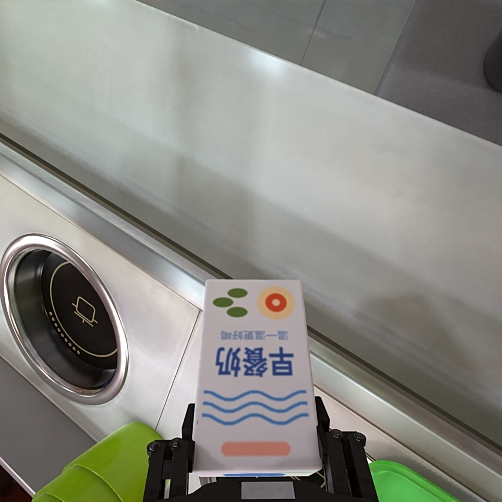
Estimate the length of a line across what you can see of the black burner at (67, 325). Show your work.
True size ~ 23.3 cm
Edge pixels: (15, 239), (111, 399)
Apparent size = sqrt((111 - 15)**2 + (399 - 239)**2) = 187 px
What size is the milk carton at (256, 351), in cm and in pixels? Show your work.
True size ~ 10.4 cm
Edge pixels: (256, 279), (257, 476)
Apparent size = sqrt((257 - 256)**2 + (476 - 279)**2) = 197 px
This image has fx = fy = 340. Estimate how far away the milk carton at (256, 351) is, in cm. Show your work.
Depth = focal length * true size / apparent size = 340 * 10.4 / 197 = 17.9 cm
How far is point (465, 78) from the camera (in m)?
0.698
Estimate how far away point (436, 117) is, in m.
0.738
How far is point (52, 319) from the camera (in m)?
0.515
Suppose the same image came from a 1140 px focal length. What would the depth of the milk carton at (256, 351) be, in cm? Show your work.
Depth = focal length * true size / apparent size = 1140 * 10.4 / 197 = 60.2 cm
